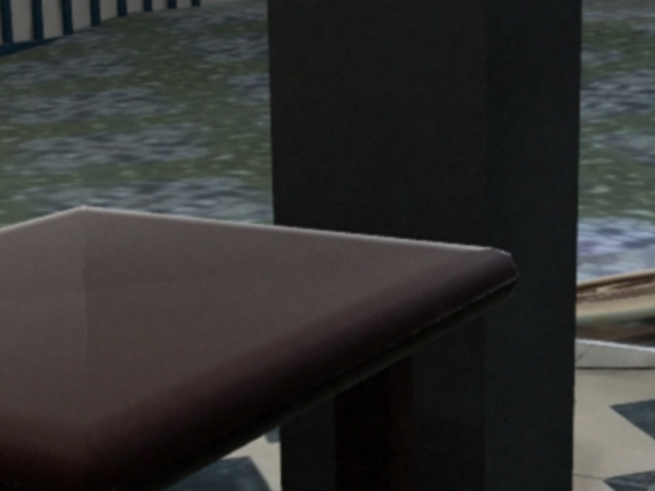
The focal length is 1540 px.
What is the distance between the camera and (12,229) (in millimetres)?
880

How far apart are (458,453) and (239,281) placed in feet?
0.699

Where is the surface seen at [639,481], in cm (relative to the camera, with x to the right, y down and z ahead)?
(23.2, 17.6, 113.8)

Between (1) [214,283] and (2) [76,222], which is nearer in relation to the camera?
(1) [214,283]

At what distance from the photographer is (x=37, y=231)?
0.874m

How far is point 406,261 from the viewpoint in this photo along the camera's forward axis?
0.783 metres

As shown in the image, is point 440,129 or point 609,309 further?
point 609,309

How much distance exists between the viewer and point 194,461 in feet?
1.848

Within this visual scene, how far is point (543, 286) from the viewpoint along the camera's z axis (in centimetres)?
93.7

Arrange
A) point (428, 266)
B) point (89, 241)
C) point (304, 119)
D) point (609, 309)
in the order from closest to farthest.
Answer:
1. point (428, 266)
2. point (89, 241)
3. point (304, 119)
4. point (609, 309)

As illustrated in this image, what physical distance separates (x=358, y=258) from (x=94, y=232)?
0.165 m

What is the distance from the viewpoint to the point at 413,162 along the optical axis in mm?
869

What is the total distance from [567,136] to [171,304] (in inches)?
13.32

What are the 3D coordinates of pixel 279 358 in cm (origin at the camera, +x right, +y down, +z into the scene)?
(-1.9, 4.6, 62.4)

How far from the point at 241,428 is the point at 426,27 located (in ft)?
1.097

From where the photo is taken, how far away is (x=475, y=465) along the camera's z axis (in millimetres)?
887

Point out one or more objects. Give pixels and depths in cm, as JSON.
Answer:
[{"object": "low stool", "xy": [187, 323], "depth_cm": 67.5}]

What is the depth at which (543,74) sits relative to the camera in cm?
90.5
